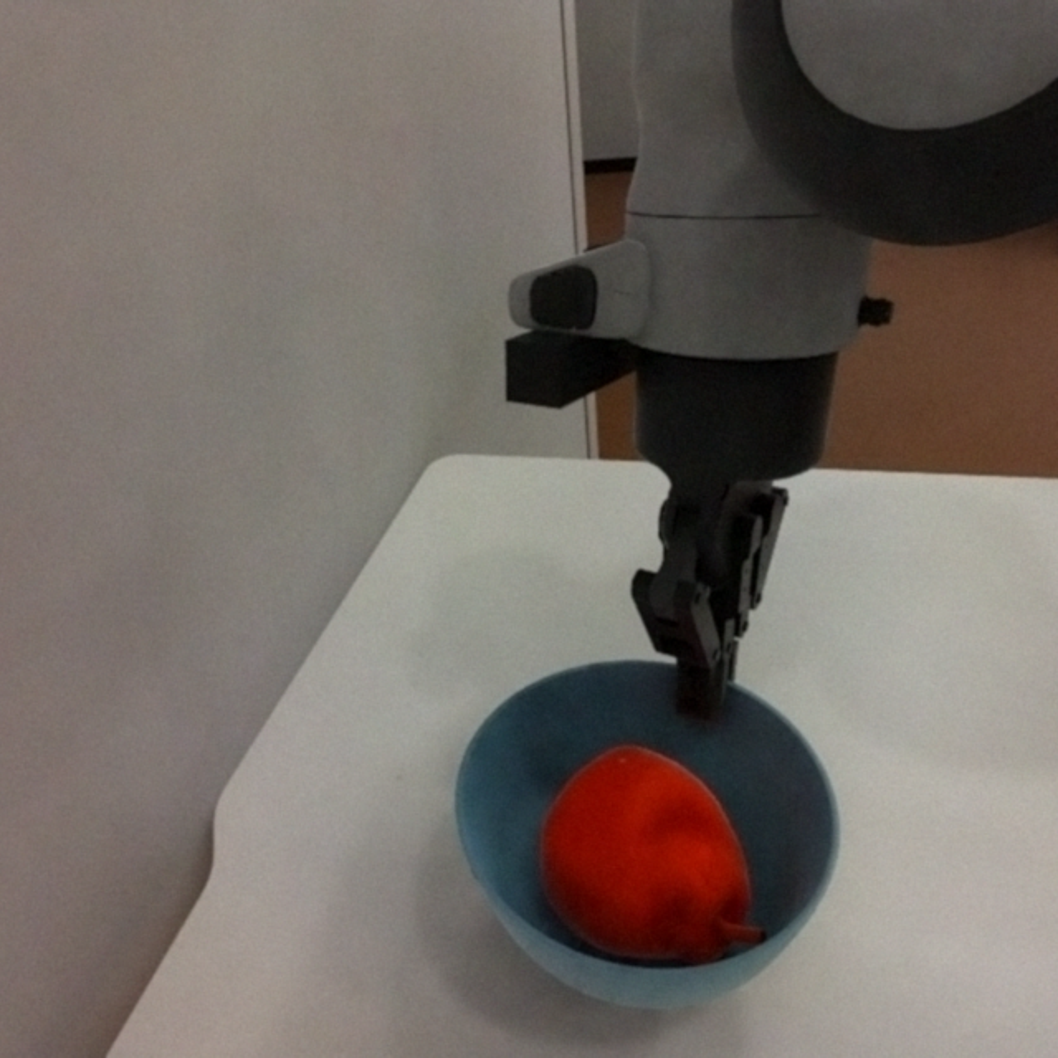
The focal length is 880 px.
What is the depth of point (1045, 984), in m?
0.370
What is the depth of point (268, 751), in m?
0.536
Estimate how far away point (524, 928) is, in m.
0.311
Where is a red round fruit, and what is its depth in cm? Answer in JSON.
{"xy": [600, 867], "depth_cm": 33.9}
